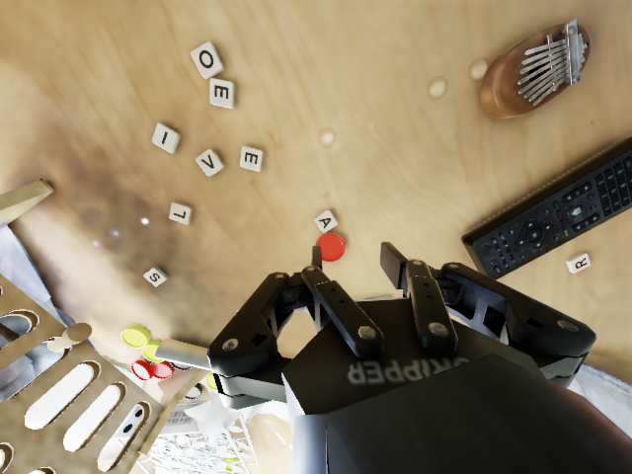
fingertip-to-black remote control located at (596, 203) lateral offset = Right 0.219 m
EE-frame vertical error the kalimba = Up 0.132 m
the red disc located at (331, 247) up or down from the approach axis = Down
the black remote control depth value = 0.181 m
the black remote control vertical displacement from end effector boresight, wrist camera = Up 0.037 m
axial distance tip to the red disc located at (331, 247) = 0.043 m
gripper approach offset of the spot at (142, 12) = 0.052 m
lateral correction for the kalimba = Right 0.126 m
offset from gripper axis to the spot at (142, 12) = Left 0.159 m / up 0.178 m
